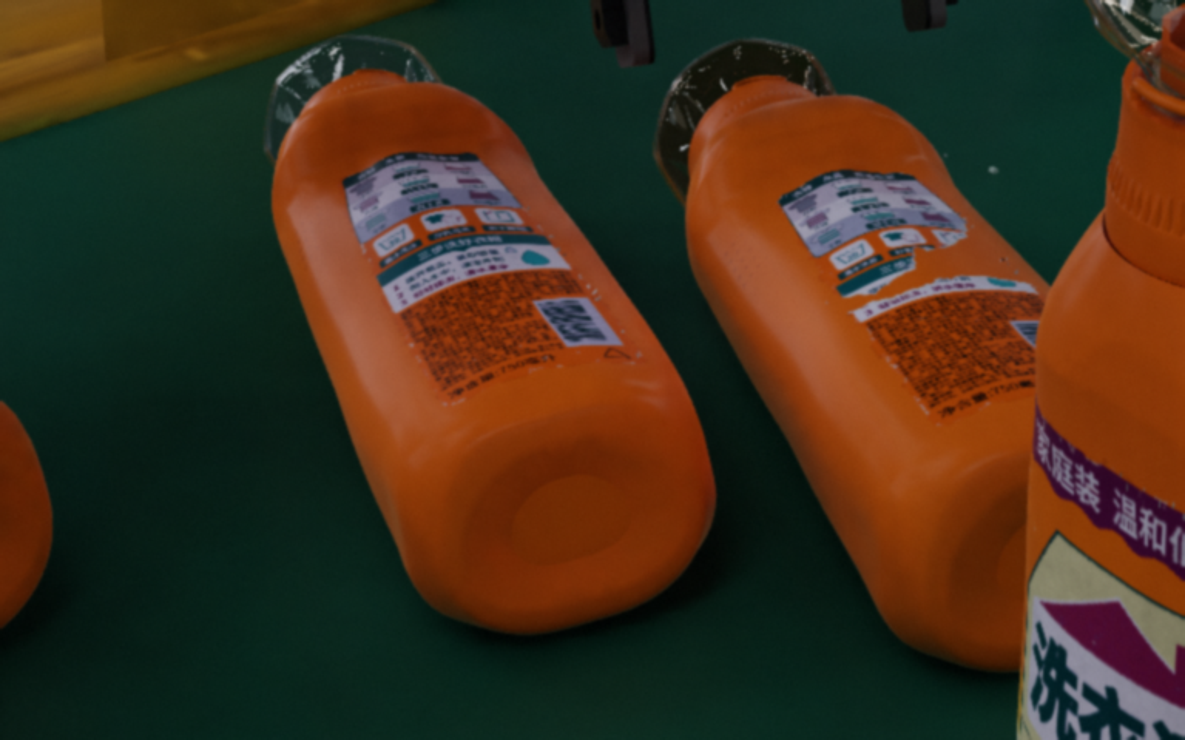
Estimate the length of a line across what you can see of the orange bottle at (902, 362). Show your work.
True size ≈ 8.2 cm
Edges: (781, 430), (1046, 283)
Size in pixels = √((1046 − 781)² + (430 − 283)²) = 303 px
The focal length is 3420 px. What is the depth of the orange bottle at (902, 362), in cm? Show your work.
Distance = focal length × true size ÷ size in pixels = 3420 × 8.2 ÷ 303 = 92.6 cm
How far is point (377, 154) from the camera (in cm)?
102.8
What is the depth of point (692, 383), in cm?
102.3
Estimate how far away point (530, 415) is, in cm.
86.5
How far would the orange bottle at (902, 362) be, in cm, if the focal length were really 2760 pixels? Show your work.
Distance = focal length × true size ÷ size in pixels = 2760 × 8.2 ÷ 303 = 74.7 cm
